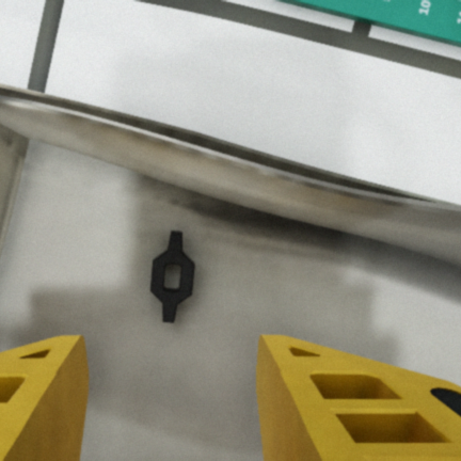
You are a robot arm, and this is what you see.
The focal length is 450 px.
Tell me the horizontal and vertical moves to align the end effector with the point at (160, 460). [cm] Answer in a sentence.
Move 0 cm to the left and 5 cm down to align with the point at (160, 460).
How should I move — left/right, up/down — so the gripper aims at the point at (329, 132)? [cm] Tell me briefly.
About 4 cm to the right and 3 cm up.
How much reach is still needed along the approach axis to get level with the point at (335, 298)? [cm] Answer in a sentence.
That'd be 3 cm.
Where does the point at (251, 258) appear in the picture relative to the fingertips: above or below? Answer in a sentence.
The point at (251, 258) appears above the fingertips in the picture.
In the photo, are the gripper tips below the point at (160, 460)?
No.
